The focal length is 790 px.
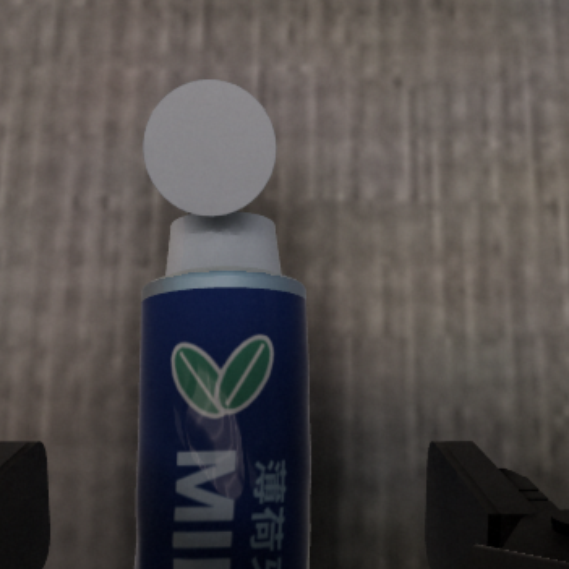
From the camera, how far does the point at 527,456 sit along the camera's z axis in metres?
0.19

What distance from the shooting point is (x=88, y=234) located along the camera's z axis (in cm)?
20.3

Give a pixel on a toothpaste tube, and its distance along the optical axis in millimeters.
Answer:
(222, 491), 149 millimeters

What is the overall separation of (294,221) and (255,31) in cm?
5.5

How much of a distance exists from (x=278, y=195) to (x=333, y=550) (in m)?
0.09

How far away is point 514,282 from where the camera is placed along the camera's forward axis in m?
0.20

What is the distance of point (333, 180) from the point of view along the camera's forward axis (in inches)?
8.19

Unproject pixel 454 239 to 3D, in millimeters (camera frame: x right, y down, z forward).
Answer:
(43, -11, 204)

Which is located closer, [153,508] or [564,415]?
[153,508]

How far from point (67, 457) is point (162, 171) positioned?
0.250 feet

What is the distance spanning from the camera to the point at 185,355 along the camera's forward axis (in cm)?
15.7

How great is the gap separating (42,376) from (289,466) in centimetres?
7.2

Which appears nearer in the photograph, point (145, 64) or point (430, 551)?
point (430, 551)

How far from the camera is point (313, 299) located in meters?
0.20

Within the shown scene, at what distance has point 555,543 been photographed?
0.09 meters

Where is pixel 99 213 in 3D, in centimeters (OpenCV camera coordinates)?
(-4.7, -1.8, 20.4)

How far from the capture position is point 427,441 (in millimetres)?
190
